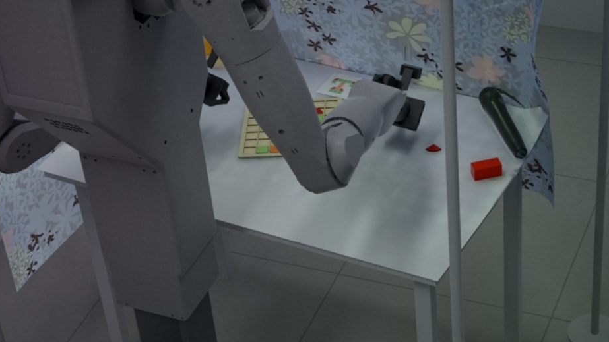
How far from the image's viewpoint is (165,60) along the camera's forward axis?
102.24 inches

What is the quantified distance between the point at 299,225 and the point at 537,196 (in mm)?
1367

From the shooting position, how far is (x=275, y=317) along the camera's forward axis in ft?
12.794

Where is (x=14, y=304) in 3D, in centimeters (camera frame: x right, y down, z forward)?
(-80.5, 37.2, 403.7)

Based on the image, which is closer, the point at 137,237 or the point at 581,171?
the point at 137,237

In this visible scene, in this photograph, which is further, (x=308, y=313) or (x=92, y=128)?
(x=308, y=313)

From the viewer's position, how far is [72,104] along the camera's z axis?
7.903 ft

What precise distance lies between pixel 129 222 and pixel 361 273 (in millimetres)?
1334

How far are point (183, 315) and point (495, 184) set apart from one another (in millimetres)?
722

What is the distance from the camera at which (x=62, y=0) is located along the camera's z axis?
227.3cm

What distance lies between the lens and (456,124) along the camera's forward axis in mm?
2418

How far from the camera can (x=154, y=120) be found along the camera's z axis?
2.599m

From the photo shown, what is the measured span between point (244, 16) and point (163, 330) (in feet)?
2.721

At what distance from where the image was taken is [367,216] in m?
3.034

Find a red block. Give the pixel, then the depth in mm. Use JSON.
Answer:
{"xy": [477, 167], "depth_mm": 3084}

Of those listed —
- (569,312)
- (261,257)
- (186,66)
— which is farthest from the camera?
(261,257)

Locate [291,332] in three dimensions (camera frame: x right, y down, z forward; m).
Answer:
(-0.033, 0.428, 3.849)

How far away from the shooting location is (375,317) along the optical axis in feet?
12.687
